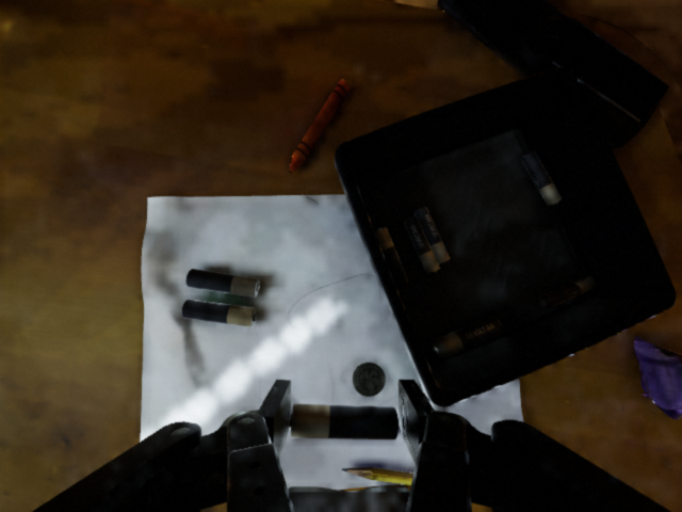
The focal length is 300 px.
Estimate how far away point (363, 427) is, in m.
0.135
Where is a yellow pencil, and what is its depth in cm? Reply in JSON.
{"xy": [378, 474], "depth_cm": 21.2}
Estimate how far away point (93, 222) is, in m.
0.227
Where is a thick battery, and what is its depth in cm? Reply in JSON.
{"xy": [306, 419], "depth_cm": 13.3}
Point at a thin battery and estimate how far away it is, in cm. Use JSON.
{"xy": [531, 160], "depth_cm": 23.0}
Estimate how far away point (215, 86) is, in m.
0.241
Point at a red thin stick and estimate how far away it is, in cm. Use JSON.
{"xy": [309, 139], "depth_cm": 23.3}
